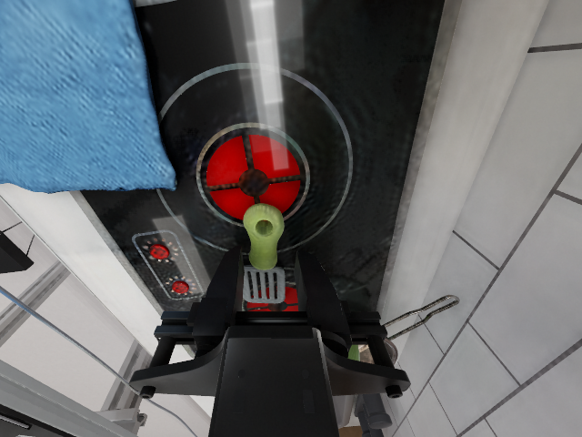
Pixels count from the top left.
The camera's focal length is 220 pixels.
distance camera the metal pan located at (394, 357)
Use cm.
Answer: 18.9 cm
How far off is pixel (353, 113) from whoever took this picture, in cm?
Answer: 10.5 cm
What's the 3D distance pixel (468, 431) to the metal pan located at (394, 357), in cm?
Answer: 6.1 cm
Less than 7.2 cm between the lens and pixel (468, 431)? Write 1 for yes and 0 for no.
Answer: 0
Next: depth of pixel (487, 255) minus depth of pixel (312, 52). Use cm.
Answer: 4.7 cm
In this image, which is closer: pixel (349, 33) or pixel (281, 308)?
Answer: pixel (349, 33)
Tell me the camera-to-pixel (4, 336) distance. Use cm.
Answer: 44.2 cm
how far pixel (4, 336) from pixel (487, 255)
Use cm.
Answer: 88.0 cm
